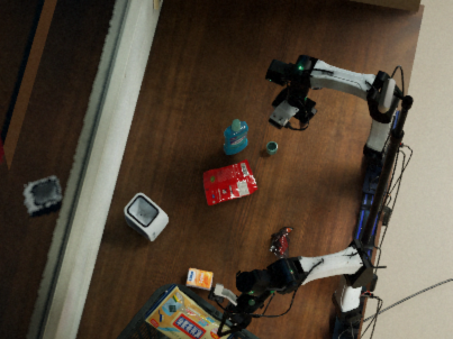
**Before the grasp: does the red snack bag at pixel (241,176) fit within a 0.05 m grip aperture?**
no

**What's the span of the red snack bag at pixel (241,176) along its longest direction?**
0.15 m

